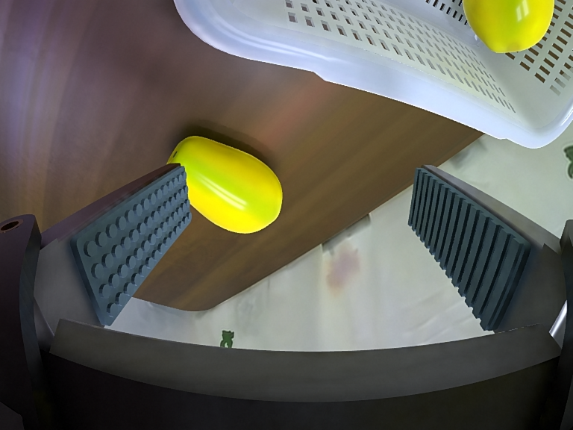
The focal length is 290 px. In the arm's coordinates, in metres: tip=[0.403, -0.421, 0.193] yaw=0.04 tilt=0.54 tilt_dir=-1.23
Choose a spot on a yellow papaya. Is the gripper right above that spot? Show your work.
Yellow papaya: pixel (212, 184)
Spot straight below the gripper: (269, 59)
Error right in the image ≈ -0.053 m
Error up in the image ≈ -0.069 m
Image right, in the arm's axes = (cos(yaw), sin(yaw)) = (cos(0.04), sin(0.04)) = (0.999, 0.040)
Image up, in the arm's axes = (-sin(yaw), cos(yaw)) = (-0.040, 0.999)
Move = error right * image right + error up * image up = -0.053 * (0.999, 0.040) + (-0.069) * (-0.040, 0.999) = (-0.050, -0.071) m
Goal = tip + move = (0.403, -0.421) + (-0.050, -0.071) = (0.353, -0.492) m
Length of the move = sqrt((-0.050)^2 + (-0.071)^2) = 0.087 m
Lined up (within 0.02 m)? 0.087 >= 0.02, so no
